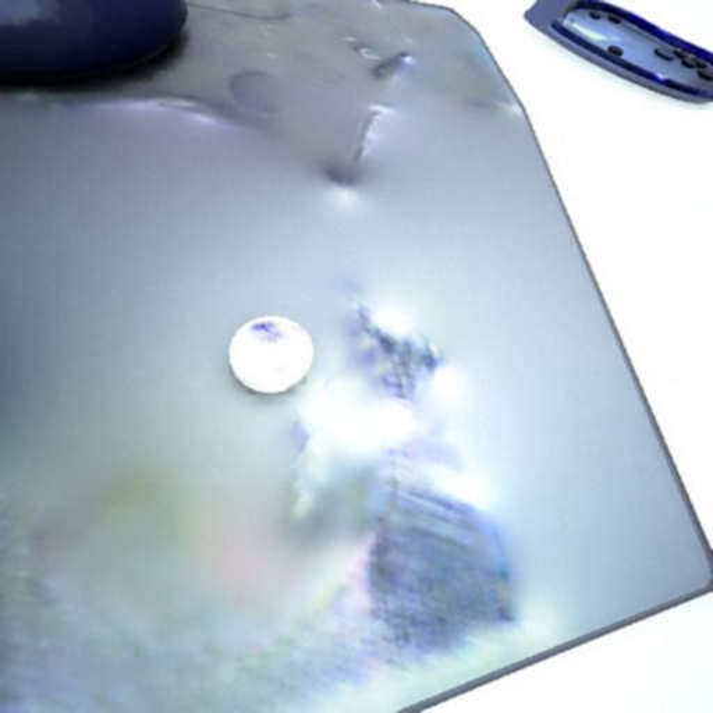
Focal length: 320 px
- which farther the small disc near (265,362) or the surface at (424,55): The surface at (424,55)
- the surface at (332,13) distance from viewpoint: 18.9 cm
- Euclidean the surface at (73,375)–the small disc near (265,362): 4.4 cm
